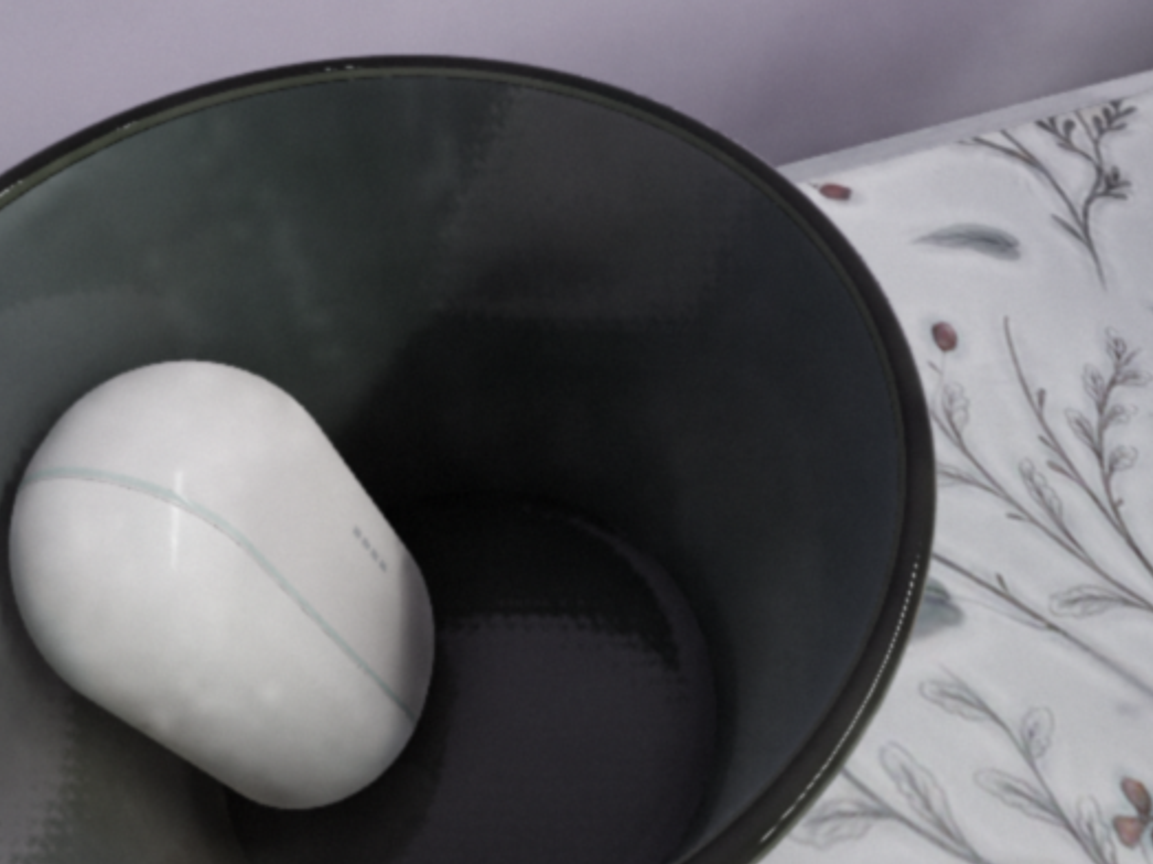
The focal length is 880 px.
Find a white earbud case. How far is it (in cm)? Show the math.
Position in the image: (197, 613)
Edge pixels: (138, 729), (324, 434)
Size in the image = sqrt((324 - 138)^2 + (729 - 434)^2) = 349 px
Real size: about 3.6 cm
Depth = focal length * real size / size in the image = 880 * 3.6 / 349 = 9.1 cm
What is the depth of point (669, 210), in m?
0.100
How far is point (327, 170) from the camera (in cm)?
10.2
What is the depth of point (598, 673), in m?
0.144
